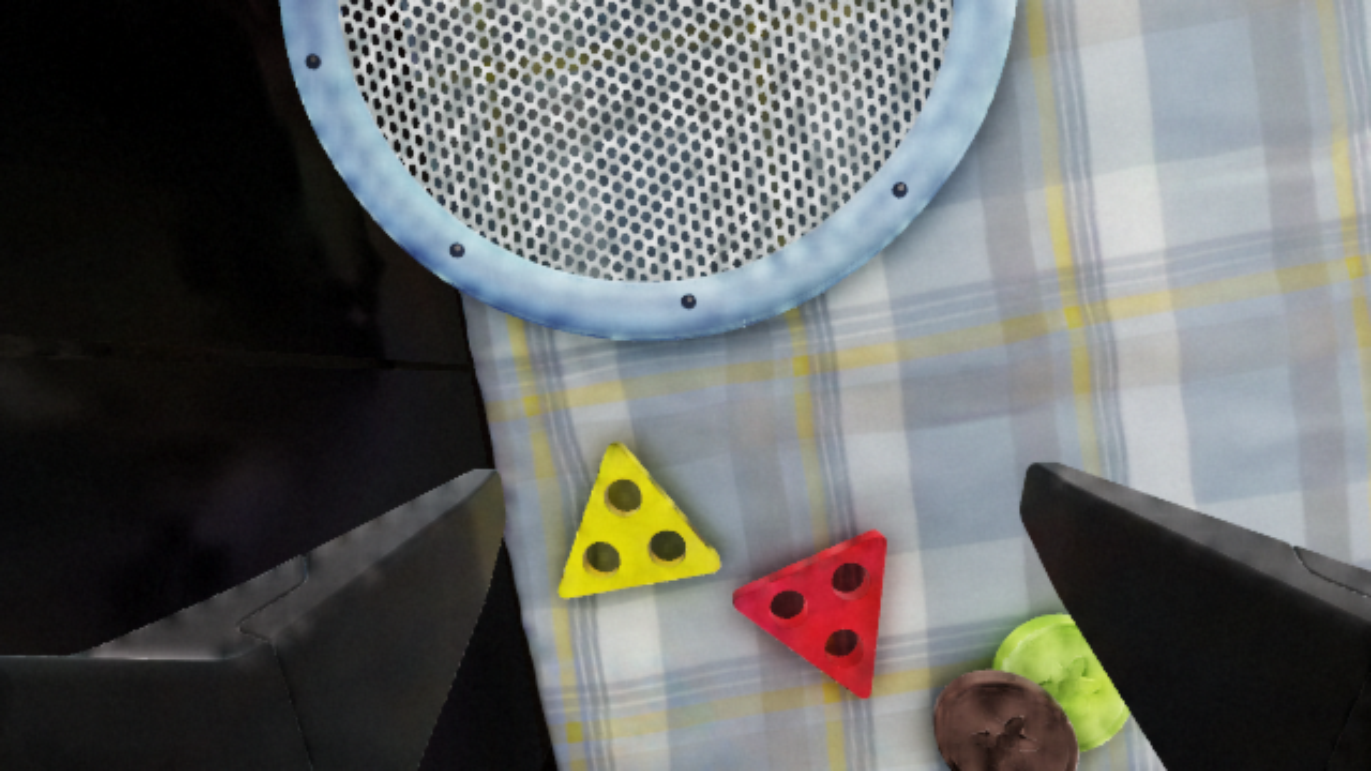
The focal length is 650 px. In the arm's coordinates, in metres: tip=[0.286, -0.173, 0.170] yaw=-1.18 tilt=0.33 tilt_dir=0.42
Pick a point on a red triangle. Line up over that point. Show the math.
Red triangle: at (817, 575)
Where the gripper would land: (733, 431)
Gap right in the image ≈ 0.025 m
Gap up in the image ≈ -0.046 m
Image right, in the arm's axes = (cos(yaw), sin(yaw)) = (cos(-1.18), sin(-1.18)) = (0.381, -0.925)
Image up, in the arm's axes = (-sin(yaw), cos(yaw)) = (0.925, 0.381)
Move = gap right · image right + gap up · image up = 0.025 · (0.381, -0.925) + (-0.046) · (0.925, 0.381) = (-0.033, -0.041) m
Goal = tip + move = (0.286, -0.173) + (-0.033, -0.041) = (0.253, -0.214) m
Distance to move = √((-0.033)² + (-0.041)²) = 0.053 m
Lined up to begin with (within 0.02 m)? 0.053 ≥ 0.02, so no
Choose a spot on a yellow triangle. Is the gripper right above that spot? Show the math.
Yellow triangle: at (633, 536)
Where the gripper would land: (733, 431)
Gap right in the image ≈ -0.033 m
Gap up in the image ≈ -0.033 m
Image right, in the arm's axes = (cos(yaw), sin(yaw)) = (cos(-1.18), sin(-1.18)) = (0.381, -0.925)
Image up, in the arm's axes = (-sin(yaw), cos(yaw)) = (0.925, 0.381)
Move = gap right · image right + gap up · image up = -0.033 · (0.381, -0.925) + (-0.033) · (0.925, 0.381) = (-0.043, 0.018) m
Goal = tip + move = (0.286, -0.173) + (-0.043, 0.018) = (0.243, -0.155) m
Distance to move = √((-0.043)² + 0.018²) = 0.047 m
Lined up (within 0.02 m)? 0.047 ≥ 0.02, so no
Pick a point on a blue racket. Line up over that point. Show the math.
Blue racket: at (967, 106)
Where the gripper would land: (733, 431)
Gap right in the image ≈ 0.070 m
Gap up in the image ≈ 0.098 m
Image right, in the arm's axes = (cos(yaw), sin(yaw)) = (cos(-1.18), sin(-1.18)) = (0.381, -0.925)
Image up, in the arm's axes = (-sin(yaw), cos(yaw)) = (0.925, 0.381)
Move = gap right · image right + gap up · image up = 0.070 · (0.381, -0.925) + 0.098 · (0.925, 0.381) = (0.117, -0.027) m
Goal = tip + move = (0.286, -0.173) + (0.117, -0.027) = (0.403, -0.200) m
Distance to move = √(0.117² + (-0.027)²) = 0.120 m
Lined up to begin with (within 0.02 m)? 0.120 ≥ 0.02, so no
